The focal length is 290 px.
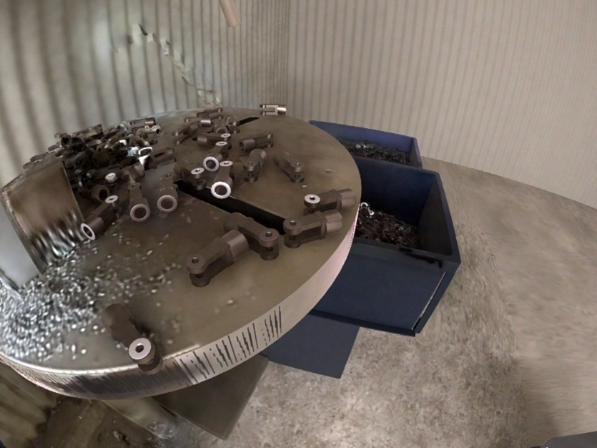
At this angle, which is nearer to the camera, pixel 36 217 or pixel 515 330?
pixel 36 217

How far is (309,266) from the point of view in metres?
0.144

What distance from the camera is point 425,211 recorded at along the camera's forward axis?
2.030ft

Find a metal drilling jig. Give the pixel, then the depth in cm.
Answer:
(46, 222), 12.6 cm

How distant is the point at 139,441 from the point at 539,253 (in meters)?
2.274

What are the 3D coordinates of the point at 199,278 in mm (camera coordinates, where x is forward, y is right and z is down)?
(130, -47, 26)

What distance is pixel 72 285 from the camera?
12.3cm

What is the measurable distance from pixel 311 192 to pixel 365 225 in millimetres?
409

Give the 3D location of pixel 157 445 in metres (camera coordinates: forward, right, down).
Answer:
(0.658, -0.451, 0.698)

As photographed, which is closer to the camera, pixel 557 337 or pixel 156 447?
pixel 156 447

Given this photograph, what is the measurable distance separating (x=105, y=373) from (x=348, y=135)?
106.8cm

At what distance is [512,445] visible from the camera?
2.007 feet

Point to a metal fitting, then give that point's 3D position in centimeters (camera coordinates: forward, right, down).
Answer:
(247, 144), at (24.3, -4.4, -6.8)

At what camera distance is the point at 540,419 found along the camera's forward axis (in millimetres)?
661

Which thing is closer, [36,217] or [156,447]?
[36,217]

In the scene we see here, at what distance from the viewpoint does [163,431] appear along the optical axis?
64.2 centimetres

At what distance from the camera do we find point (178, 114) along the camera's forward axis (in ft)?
1.181

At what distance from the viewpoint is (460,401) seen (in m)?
0.794

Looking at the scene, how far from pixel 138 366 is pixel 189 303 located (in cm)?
3.8
